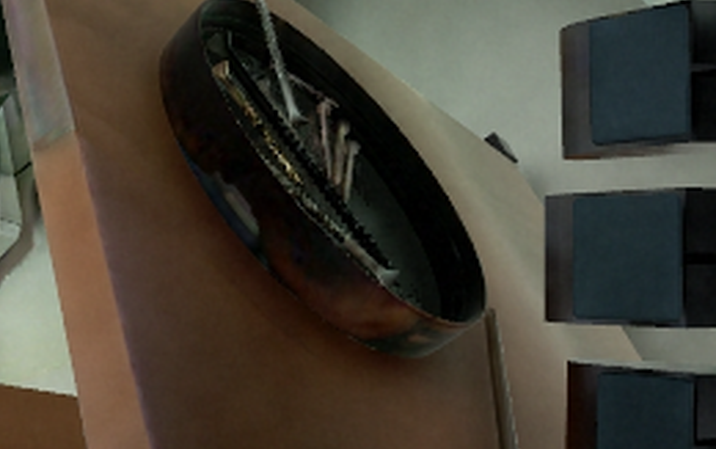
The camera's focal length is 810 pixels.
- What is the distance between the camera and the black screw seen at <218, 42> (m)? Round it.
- ~0.24 metres
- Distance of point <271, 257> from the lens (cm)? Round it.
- ~19 centimetres
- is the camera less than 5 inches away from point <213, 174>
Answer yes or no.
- No
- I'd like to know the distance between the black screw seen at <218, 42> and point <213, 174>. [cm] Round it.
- ~6 centimetres
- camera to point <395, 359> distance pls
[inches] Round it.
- ~9 inches
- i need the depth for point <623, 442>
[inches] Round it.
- ~6 inches
